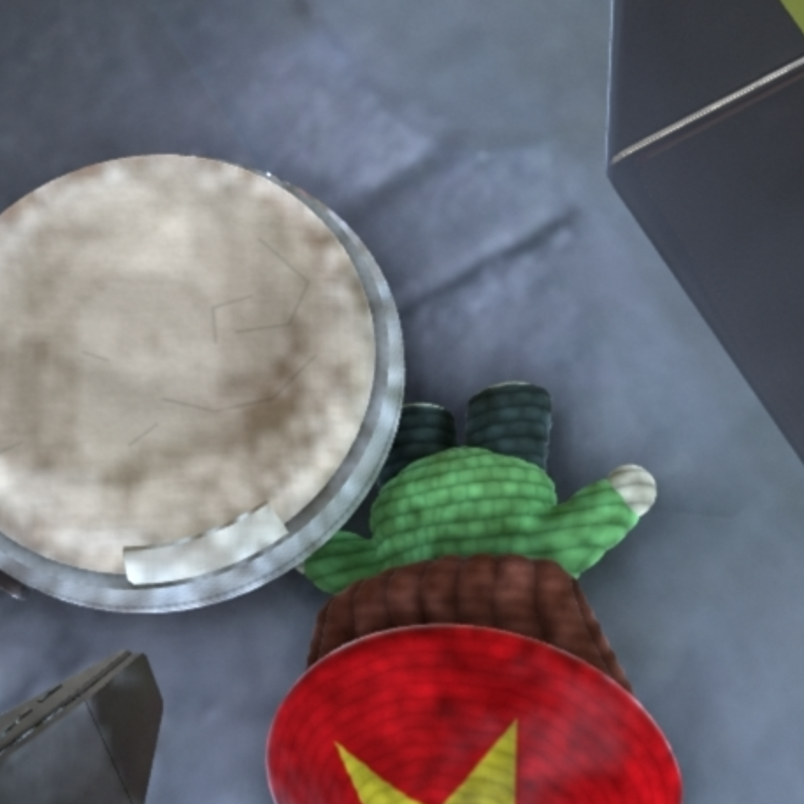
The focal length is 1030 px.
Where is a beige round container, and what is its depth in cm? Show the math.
Location: (85, 327)
Edge pixels: (157, 154), (157, 612)
Size in pixels = 612 - 154 = 458 px
Actual size ≈ 9.6 cm
Depth = focal length · actual size / size in pixels = 1030 · 9.6 / 458 = 21.6 cm
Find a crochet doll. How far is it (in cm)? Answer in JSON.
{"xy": [485, 717], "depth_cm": 16.9}
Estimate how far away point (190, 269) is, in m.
0.210
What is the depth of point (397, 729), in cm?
17.2
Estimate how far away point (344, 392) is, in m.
0.206
